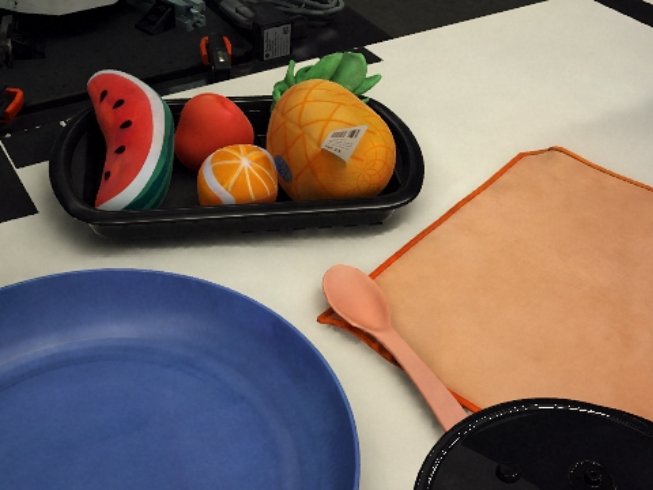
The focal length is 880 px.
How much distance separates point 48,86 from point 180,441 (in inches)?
17.77

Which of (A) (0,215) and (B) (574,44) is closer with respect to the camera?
(A) (0,215)

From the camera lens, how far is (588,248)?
23.49 inches

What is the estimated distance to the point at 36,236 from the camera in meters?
0.57

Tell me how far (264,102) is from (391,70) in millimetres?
161

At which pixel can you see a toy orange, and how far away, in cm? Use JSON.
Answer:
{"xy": [238, 172], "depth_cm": 56.8}

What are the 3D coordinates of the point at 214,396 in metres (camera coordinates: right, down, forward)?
(-0.060, 0.081, 0.471)

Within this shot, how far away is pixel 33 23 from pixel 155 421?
1.861 ft

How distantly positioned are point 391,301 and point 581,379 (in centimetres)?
11.9

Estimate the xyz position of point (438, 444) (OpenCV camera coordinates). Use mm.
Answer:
(45, 79, 353)

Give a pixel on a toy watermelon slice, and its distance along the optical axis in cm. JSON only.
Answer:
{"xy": [138, 183], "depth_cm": 56.3}

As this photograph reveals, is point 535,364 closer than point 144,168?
Yes

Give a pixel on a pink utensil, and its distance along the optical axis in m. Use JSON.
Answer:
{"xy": [357, 304], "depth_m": 0.531}

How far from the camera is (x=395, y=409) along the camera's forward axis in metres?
0.48

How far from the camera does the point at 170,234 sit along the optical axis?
0.58 m

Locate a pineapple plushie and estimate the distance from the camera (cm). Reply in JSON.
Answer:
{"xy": [323, 123], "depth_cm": 56.1}

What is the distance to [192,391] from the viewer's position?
473 millimetres

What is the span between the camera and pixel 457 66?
31.40 inches

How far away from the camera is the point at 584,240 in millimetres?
604

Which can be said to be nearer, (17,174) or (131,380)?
(131,380)

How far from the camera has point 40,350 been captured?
48.4 centimetres
